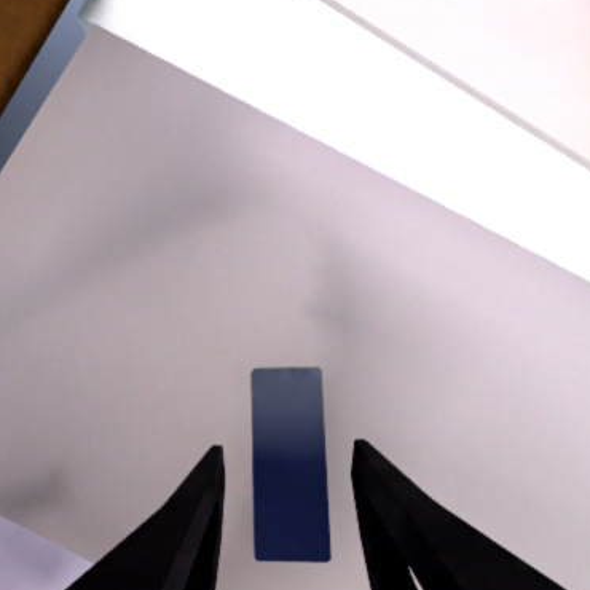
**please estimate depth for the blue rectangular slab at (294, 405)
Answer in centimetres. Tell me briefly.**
Roughly 11.8 centimetres from the viewpoint.

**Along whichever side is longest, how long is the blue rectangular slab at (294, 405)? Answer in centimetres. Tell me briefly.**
close to 5.8 centimetres

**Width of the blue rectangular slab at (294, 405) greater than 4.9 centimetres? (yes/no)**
no

